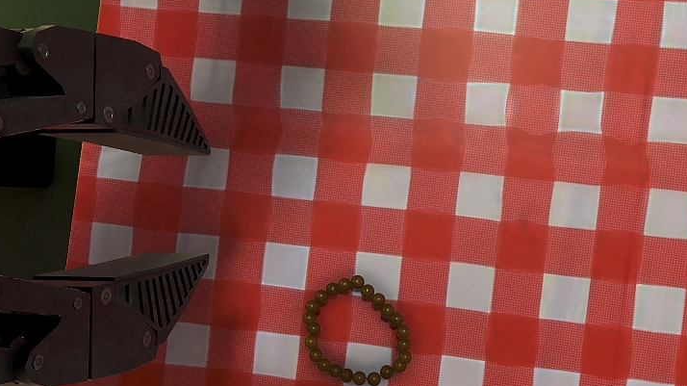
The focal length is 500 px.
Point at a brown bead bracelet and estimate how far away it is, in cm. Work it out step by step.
Location: (401, 330)
Edges: (315, 293), (392, 377)
Size in the image = sqrt((392 - 315)**2 + (377 - 293)**2) = 114 px
True size ~ 6.3 cm
Distance = focal length * true size / size in the image = 500 * 6.3 / 114 = 27.6 cm
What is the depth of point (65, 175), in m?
0.725
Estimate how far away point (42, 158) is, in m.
0.702
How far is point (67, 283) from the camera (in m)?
0.134
